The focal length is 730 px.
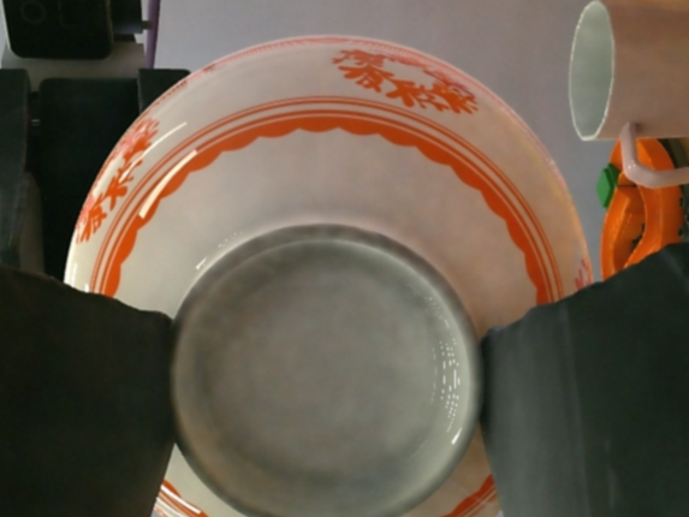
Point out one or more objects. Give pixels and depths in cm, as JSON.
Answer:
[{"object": "pink mug", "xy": [665, 53], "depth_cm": 40.4}]

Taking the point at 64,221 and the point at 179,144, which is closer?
the point at 179,144

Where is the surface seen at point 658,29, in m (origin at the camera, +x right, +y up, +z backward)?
(0.175, 0.128, -0.406)

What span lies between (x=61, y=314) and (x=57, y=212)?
234 millimetres

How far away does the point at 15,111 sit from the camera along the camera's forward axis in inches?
10.67

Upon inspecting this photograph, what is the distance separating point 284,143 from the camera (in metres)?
0.116

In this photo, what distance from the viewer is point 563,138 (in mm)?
734

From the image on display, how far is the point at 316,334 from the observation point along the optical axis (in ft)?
0.361

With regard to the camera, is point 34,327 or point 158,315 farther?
point 158,315

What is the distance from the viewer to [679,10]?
41.4cm

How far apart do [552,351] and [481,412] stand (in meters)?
0.037

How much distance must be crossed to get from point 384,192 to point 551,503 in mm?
54

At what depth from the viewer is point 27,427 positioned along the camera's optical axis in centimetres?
6.1

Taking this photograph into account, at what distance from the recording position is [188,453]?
0.344 ft

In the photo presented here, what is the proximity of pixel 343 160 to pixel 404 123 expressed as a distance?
1.3cm

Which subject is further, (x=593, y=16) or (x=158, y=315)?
(x=593, y=16)

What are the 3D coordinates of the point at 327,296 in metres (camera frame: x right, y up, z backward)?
(-0.003, -0.006, -0.109)

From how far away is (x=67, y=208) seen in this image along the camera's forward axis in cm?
28.5
